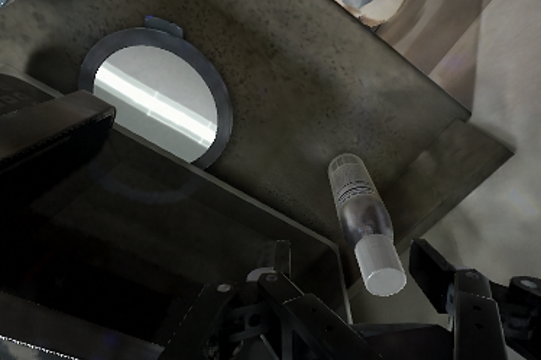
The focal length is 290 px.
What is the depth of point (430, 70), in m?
0.536
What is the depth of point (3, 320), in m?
0.162
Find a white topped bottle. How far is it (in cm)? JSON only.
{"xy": [347, 187], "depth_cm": 32.6}
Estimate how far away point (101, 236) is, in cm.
22.8
